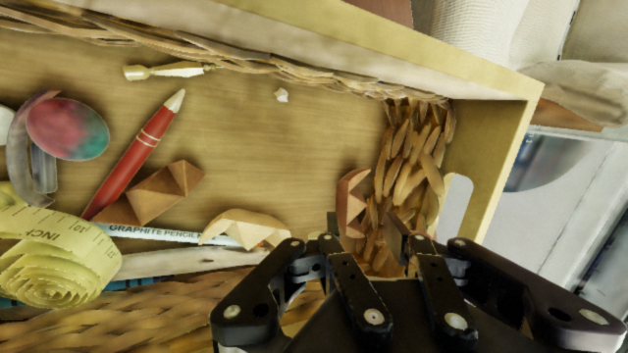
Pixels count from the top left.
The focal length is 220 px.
(1) Give me the in-plane correction for aiming the gripper at point (x=284, y=190).
Solution: Left by 2.5 inches, then up by 0.6 inches.
(2) How much up-down offset separates point (x=301, y=185) from the TCP's approach line in the tool frame?
Solution: Up by 0.7 inches.
(3) Estimate how much forward motion is left before the fingertips come level with point (x=301, y=185).
Solution: 1.5 inches.
(4) Depth reading at point (x=284, y=190)?
Solution: 7.8 inches.
(5) Does the robot need to move its hand up or down, as its camera sees things, to point at point (x=366, y=232)?
Solution: Down.
